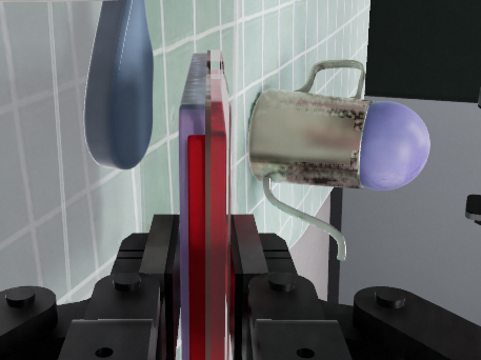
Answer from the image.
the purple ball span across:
1.9 in
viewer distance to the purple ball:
16.5 in
